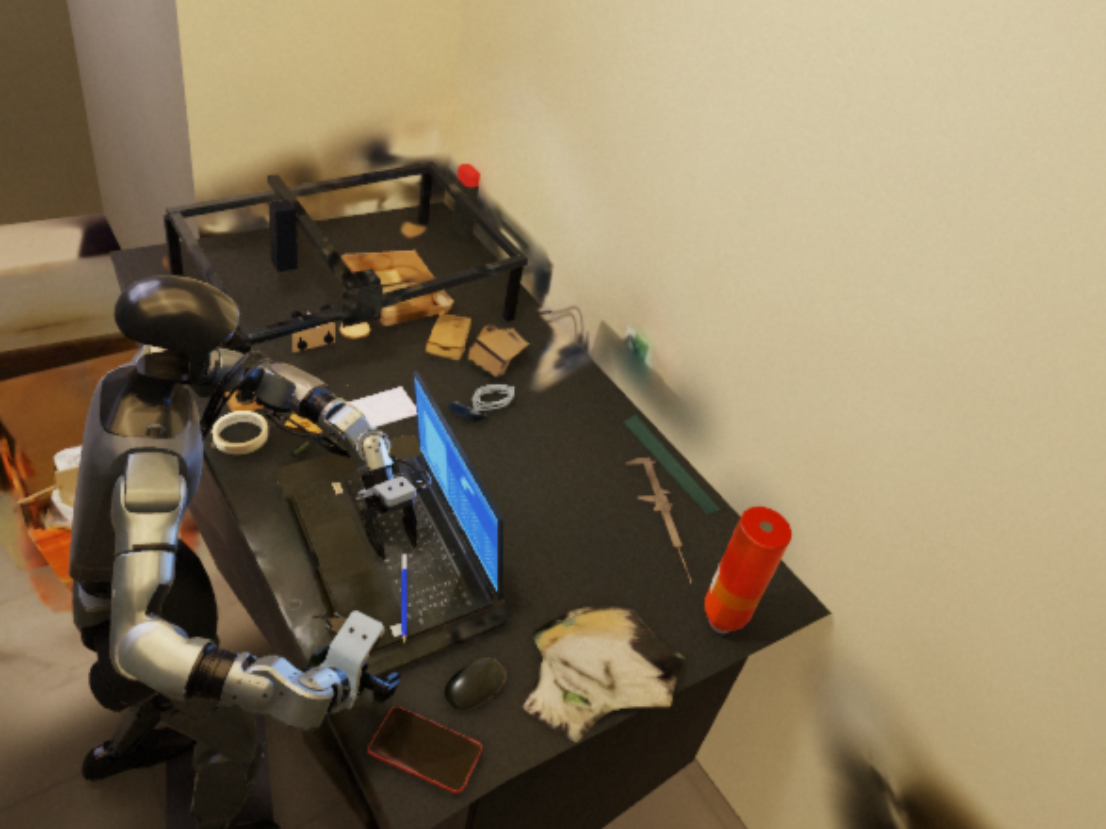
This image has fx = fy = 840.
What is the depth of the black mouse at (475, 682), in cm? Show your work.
Actual span ≈ 9.5 cm
Endpoints: (446, 702), (500, 666)
Span in the image = sqrt((500 - 446)^2 + (702 - 666)^2) = 65 px
Distance = focal length * actual span / span in the image = 840 * 9.5 / 65 = 122.8 cm
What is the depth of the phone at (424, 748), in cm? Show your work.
Actual span ≈ 14.9 cm
Endpoints: (378, 728), (472, 770)
Span in the image = sqrt((472 - 378)^2 + (770 - 728)^2) = 103 px
Distance = focal length * actual span / span in the image = 840 * 14.9 / 103 = 121.5 cm
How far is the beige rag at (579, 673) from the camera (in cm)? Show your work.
Actual span ≈ 23.9 cm
Endpoints: (529, 693), (662, 642)
Span in the image = sqrt((662 - 529)^2 + (693 - 642)^2) = 142 px
Distance = focal length * actual span / span in the image = 840 * 23.9 / 142 = 141.4 cm
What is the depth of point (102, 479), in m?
1.08
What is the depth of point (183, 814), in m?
1.70
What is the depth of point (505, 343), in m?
1.88
